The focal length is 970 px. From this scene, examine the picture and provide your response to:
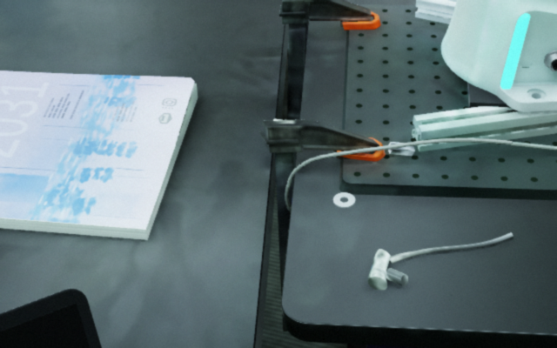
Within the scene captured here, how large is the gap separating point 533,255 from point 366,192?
15.0 cm

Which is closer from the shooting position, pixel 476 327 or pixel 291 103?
pixel 476 327

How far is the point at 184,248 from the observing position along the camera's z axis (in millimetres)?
827

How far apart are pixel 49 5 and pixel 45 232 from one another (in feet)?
1.309

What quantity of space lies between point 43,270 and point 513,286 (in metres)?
0.382

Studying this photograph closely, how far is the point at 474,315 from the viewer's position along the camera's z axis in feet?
2.390

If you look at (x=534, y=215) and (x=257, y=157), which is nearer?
(x=534, y=215)

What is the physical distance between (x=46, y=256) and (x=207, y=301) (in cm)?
15.0

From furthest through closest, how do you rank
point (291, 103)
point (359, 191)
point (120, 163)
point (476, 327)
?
point (291, 103) > point (120, 163) > point (359, 191) > point (476, 327)

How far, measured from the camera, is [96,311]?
775 millimetres

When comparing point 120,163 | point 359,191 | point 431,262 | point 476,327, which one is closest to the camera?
point 476,327

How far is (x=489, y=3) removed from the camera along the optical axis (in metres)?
0.854

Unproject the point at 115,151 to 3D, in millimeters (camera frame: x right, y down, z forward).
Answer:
(-152, -21, 907)

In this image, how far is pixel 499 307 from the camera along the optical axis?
2.408ft

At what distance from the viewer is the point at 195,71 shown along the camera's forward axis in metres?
1.033

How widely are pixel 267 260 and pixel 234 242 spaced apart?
33 mm

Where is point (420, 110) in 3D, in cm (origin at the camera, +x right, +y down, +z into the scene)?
(13.3, -5.9, 91.2)

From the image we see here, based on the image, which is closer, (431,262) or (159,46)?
(431,262)

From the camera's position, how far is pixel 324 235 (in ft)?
2.628

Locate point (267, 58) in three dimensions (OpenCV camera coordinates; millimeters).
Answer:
(-12, -124, 1049)

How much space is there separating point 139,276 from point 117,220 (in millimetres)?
60

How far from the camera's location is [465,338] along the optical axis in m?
0.721

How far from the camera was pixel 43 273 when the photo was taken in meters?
0.809
